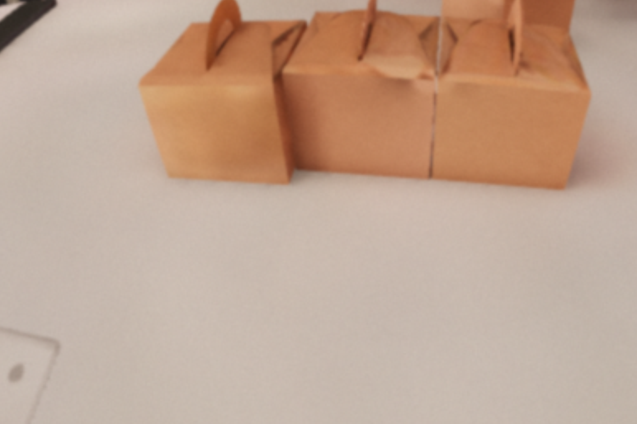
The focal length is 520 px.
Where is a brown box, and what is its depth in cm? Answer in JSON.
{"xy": [365, 78], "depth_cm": 31.4}
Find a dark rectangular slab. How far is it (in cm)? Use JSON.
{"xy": [20, 22], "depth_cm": 59.6}
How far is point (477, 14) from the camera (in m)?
0.473
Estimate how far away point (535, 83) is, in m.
0.306
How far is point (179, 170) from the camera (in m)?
0.362
